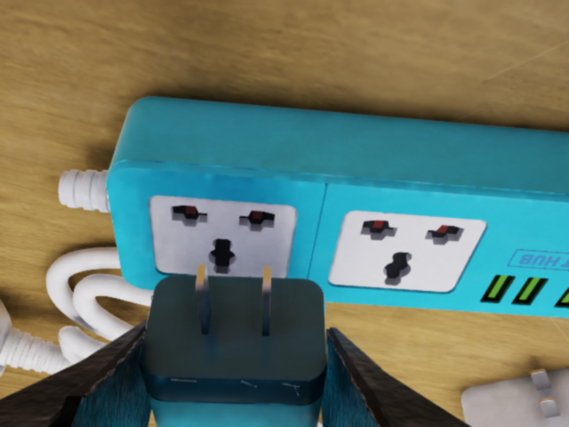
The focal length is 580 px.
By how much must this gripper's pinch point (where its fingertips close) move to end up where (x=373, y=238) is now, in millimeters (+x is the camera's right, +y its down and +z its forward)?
(34, -17, 13)

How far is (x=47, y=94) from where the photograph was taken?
156mm

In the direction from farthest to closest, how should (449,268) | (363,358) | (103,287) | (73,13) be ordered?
1. (103,287)
2. (449,268)
3. (73,13)
4. (363,358)

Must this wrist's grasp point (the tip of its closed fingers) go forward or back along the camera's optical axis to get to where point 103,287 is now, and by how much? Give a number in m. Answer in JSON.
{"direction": "forward", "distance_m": 0.055}

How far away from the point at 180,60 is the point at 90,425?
0.303 ft

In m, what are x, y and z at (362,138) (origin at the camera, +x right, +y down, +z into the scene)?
(0.020, -0.019, 0.149)

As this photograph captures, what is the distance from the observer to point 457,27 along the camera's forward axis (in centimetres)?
14.0

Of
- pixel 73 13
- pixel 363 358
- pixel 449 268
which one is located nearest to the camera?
pixel 363 358

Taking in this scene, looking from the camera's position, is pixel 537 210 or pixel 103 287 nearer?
pixel 537 210

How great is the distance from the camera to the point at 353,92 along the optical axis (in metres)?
0.154

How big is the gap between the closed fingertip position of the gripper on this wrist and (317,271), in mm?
31

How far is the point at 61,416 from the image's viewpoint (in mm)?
80

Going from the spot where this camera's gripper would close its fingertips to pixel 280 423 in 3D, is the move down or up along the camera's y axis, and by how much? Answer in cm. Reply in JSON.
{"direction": "down", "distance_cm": 2.3}

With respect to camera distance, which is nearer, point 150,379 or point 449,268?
point 150,379

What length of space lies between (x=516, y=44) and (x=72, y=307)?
174 mm

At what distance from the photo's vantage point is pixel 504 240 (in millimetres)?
151

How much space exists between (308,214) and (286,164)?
0.014 meters

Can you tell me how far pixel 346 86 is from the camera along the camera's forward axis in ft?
0.501

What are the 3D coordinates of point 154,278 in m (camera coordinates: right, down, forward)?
(-0.037, 0.019, 0.165)

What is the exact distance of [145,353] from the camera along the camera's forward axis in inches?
4.62

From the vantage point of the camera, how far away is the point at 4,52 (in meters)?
0.147

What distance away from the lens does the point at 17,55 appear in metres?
0.147

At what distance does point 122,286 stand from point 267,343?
9.2 centimetres

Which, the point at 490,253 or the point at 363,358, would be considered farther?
the point at 490,253

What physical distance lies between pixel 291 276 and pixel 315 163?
0.124 ft

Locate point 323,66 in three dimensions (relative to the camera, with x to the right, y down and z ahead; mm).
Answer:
(10, -38, 148)

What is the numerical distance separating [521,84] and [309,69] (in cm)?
5.5
